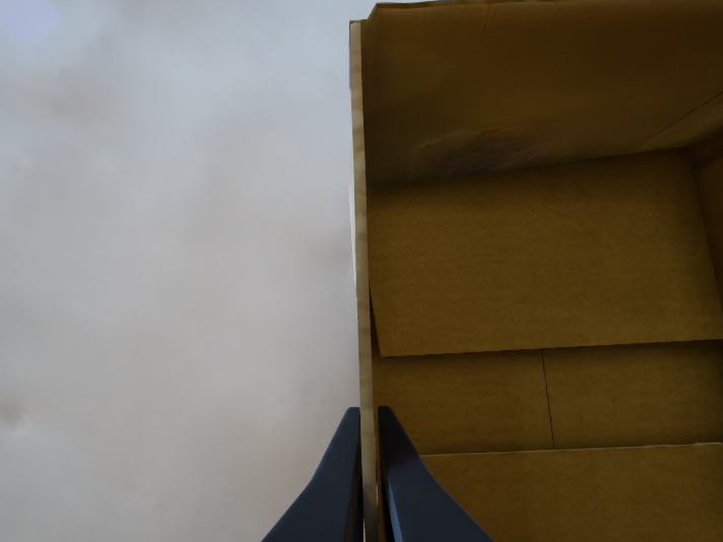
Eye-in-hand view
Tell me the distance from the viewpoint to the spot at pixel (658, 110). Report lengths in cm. Approx. 13.3 centimetres.
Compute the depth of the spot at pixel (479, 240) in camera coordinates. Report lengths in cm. Approx. 16.4 centimetres.
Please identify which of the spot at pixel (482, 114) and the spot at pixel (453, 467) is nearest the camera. The spot at pixel (482, 114).
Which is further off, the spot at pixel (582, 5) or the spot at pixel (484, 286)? The spot at pixel (484, 286).
